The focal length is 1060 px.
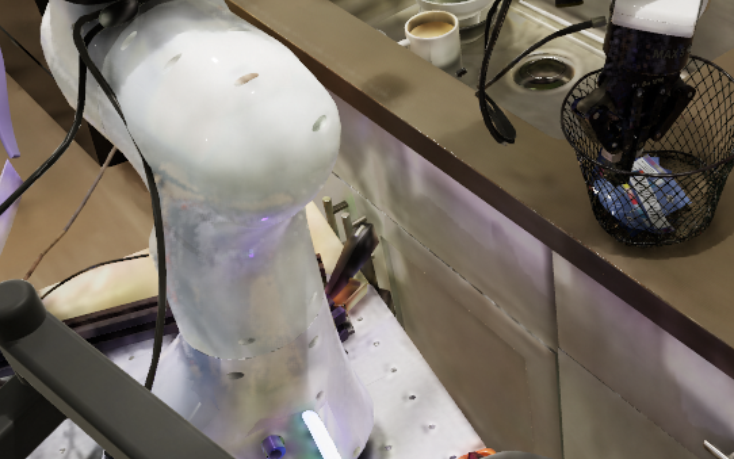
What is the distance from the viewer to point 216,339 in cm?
73.4

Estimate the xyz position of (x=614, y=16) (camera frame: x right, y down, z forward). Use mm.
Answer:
(194, -167, 821)

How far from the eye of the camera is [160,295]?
1.980 ft

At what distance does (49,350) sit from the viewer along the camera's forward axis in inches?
15.55

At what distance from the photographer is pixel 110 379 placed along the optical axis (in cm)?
37.8

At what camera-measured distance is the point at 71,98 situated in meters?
0.673

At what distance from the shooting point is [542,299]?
117.0 centimetres

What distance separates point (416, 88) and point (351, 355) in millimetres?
412

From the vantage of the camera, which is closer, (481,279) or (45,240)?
(481,279)

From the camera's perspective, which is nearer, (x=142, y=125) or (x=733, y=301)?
(x=142, y=125)

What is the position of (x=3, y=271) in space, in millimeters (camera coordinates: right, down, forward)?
(-872, 101, 2577)

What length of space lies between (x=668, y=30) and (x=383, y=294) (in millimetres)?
429

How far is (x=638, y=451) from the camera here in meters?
1.154

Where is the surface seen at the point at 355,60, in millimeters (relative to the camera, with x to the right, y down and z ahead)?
(-14, -213, 1330)

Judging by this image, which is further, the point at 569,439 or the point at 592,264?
the point at 569,439

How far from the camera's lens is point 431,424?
89.7 centimetres

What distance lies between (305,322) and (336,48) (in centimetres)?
67.7

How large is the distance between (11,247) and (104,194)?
0.864ft

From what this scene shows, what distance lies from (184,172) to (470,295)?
791mm

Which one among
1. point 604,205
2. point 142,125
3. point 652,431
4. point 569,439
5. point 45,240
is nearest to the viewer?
point 142,125

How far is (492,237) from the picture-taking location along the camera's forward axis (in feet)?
3.935

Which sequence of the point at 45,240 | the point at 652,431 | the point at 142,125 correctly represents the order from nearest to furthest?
the point at 142,125 → the point at 652,431 → the point at 45,240

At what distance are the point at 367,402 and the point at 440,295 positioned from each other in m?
0.584
